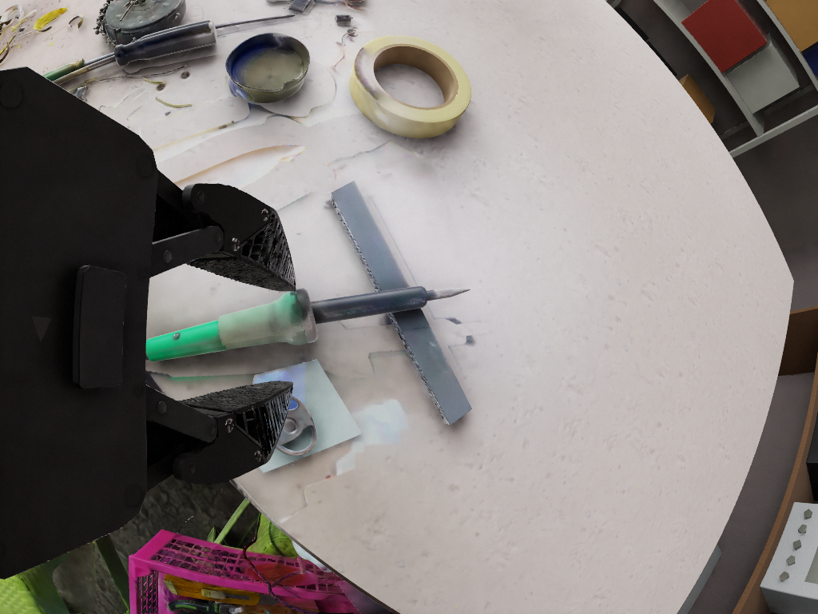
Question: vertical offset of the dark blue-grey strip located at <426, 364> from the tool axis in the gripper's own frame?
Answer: 1.7 centimetres down.

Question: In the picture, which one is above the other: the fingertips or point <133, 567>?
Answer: The fingertips.

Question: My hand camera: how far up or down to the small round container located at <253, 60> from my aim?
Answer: 21.3 centimetres up.

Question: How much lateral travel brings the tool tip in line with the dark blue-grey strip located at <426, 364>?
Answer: 6.5 centimetres to the right.

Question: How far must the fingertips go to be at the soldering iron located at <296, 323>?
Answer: About 1.5 centimetres.

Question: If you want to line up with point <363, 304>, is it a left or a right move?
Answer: Right.

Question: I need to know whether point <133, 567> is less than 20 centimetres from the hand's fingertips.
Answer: No.

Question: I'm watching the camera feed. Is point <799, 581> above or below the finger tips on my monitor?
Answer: Below.

